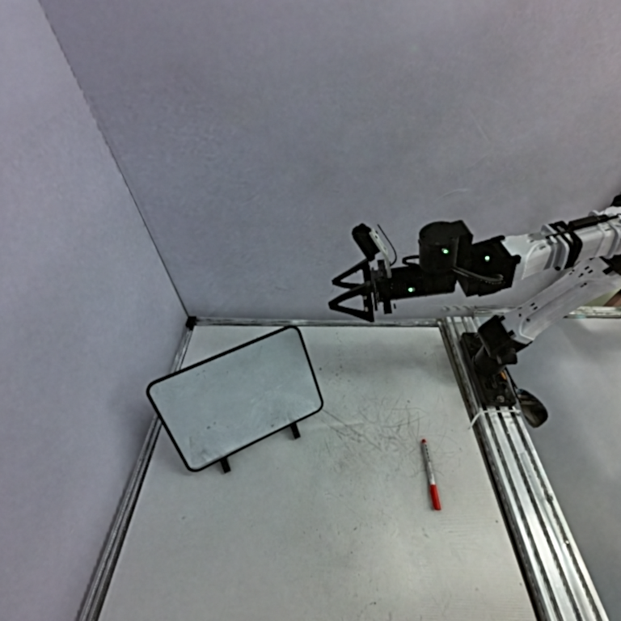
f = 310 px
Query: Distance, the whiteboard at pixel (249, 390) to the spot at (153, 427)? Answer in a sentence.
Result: My estimate is 280 mm.
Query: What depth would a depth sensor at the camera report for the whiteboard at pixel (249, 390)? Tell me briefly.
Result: Looks like 619 mm.
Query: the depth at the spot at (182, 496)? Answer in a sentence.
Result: The camera is 612 mm from the spot at (182, 496).
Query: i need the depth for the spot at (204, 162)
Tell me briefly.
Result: Somewhere near 596 mm.
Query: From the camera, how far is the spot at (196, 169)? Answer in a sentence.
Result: It's about 605 mm away.
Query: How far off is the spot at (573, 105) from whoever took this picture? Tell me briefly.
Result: About 533 mm from the camera.
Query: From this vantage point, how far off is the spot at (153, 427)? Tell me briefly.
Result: Roughly 716 mm from the viewpoint.
